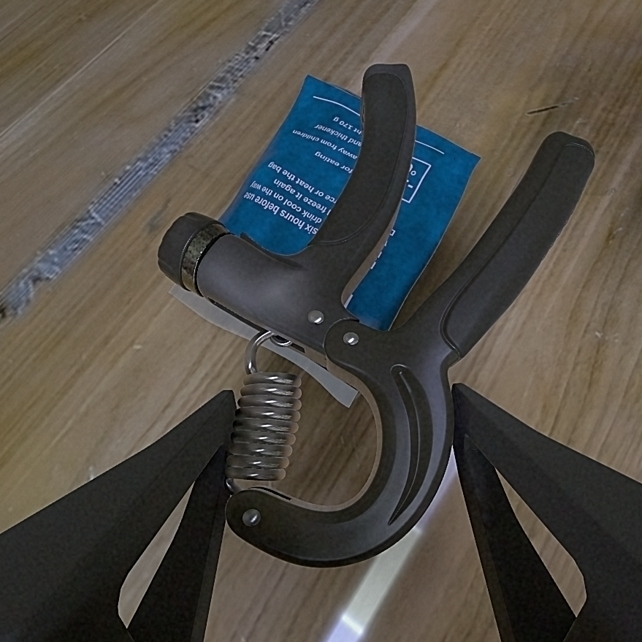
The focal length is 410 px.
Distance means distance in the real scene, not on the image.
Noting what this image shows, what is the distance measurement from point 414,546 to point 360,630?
4.1cm

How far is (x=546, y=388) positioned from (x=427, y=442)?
14.0 centimetres

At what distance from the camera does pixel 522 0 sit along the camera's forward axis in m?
0.299

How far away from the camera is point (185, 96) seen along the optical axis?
0.285 meters

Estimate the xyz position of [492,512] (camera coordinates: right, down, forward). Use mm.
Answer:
(40, 45, 94)

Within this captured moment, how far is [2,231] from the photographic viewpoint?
0.257 m

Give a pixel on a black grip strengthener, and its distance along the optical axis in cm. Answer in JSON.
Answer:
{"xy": [321, 279], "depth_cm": 11.3}

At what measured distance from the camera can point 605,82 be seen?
26.9cm

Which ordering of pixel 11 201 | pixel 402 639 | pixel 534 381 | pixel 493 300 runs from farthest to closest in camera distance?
pixel 11 201 → pixel 534 381 → pixel 402 639 → pixel 493 300

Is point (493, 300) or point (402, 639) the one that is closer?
point (493, 300)

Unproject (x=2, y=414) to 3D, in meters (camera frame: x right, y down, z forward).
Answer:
(-0.164, 0.048, 0.220)

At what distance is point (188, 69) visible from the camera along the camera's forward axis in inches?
11.56

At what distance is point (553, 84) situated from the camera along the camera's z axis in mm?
271

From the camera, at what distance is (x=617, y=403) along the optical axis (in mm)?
201

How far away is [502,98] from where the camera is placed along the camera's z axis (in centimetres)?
26.9

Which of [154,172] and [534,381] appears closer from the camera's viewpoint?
[534,381]

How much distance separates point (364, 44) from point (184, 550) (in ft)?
1.069

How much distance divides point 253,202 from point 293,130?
0.200ft
